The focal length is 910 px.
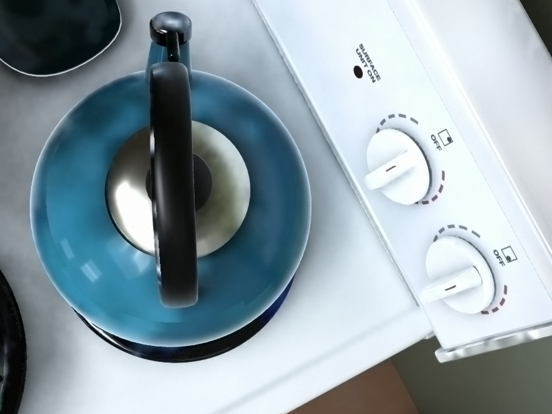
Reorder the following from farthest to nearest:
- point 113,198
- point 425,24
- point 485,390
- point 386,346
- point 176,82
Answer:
point 485,390 → point 386,346 → point 113,198 → point 176,82 → point 425,24

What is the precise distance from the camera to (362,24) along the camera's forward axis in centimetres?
53.1

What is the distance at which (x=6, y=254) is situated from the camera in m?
0.69

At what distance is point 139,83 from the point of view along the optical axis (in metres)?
0.62

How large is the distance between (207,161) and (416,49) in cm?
15.6

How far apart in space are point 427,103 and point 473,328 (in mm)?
143

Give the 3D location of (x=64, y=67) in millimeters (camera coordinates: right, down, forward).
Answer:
(-161, -107, 692)

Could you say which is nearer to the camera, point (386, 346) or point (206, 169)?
point (206, 169)

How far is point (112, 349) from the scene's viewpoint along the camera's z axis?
68.6 cm

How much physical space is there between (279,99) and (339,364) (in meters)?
0.22

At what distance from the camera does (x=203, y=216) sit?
0.58 meters

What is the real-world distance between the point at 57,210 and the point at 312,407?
108.6 centimetres

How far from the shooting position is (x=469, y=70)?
19.28 inches

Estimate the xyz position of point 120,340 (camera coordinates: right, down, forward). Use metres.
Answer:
(-0.118, 0.101, 0.685)

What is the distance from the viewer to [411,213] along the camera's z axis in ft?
1.84

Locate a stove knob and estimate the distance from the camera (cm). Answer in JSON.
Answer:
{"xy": [468, 283], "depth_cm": 51.2}

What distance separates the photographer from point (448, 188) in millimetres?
524
